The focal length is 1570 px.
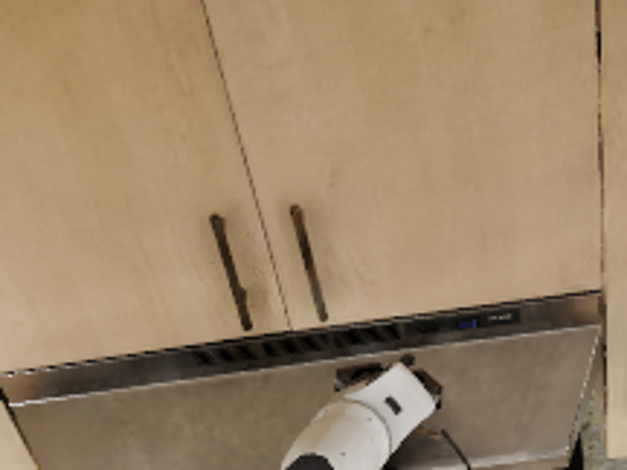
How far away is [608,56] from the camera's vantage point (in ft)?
5.307

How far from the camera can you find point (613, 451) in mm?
2176

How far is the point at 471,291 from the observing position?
6.222 feet

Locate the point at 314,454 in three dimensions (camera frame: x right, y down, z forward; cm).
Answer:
(0.1, 21.4, 153.3)

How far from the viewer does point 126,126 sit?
1659 mm

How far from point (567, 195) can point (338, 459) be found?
0.446 metres

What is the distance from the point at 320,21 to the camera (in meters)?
1.563

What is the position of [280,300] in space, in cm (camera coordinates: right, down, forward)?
(-4.0, 7.9, 189.2)

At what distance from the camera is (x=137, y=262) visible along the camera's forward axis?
1.823 m

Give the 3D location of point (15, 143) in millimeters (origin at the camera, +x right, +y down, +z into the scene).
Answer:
(-317, -97, 1668)

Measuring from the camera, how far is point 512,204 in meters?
1.782

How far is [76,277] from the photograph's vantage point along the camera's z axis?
1835 mm

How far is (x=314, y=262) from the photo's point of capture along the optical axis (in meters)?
1.840
